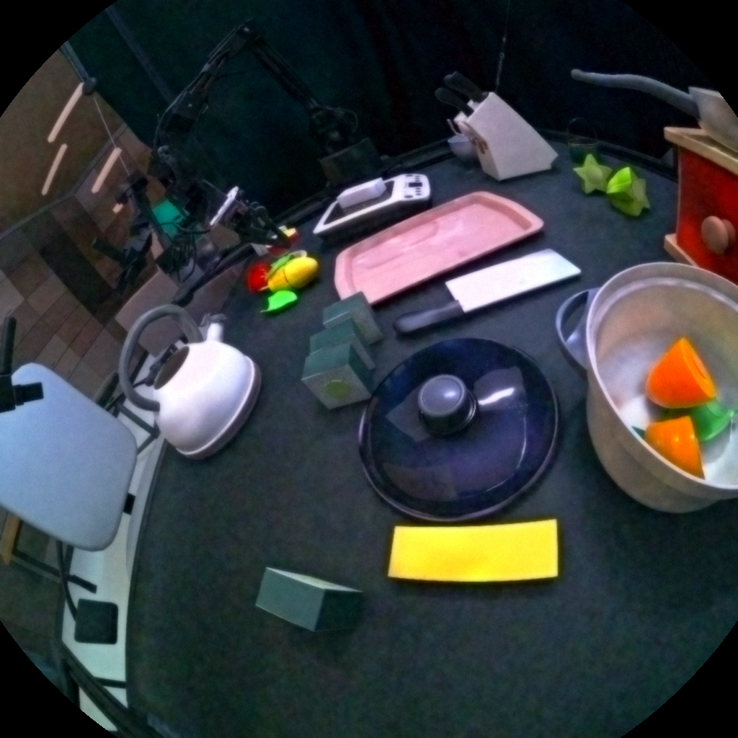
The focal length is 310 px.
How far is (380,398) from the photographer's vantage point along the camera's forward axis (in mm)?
192

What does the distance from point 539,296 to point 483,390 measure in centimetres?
10.3

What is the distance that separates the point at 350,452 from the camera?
0.192 meters

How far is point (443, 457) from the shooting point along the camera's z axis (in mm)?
148

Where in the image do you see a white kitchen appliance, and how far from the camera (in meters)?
(415, 187), 0.397 meters

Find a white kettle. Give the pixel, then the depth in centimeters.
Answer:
(222, 385), 24.3 centimeters

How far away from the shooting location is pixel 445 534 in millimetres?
123

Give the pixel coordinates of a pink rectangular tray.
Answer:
(398,254)

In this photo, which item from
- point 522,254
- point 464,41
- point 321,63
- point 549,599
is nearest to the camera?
point 549,599

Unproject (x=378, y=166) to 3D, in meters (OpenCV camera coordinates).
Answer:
(0.021, -0.437, 0.566)

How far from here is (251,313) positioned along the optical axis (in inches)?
16.32

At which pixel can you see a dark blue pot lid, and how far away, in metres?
(495,445), 0.140 metres

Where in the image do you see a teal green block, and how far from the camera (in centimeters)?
(334, 386), 20.4 centimeters

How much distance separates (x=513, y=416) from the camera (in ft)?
0.475

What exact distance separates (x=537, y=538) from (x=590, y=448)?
56mm

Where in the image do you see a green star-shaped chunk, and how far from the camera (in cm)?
[633,195], 19.1 cm

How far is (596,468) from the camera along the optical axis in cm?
11.7

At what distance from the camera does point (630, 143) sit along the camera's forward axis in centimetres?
26.2

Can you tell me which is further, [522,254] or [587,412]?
[522,254]

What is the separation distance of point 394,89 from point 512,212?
2.033 feet

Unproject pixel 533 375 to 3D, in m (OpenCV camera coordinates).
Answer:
(0.092, 0.004, 0.154)

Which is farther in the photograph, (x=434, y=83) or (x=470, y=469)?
(x=434, y=83)

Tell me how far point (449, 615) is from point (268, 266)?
1.524 feet
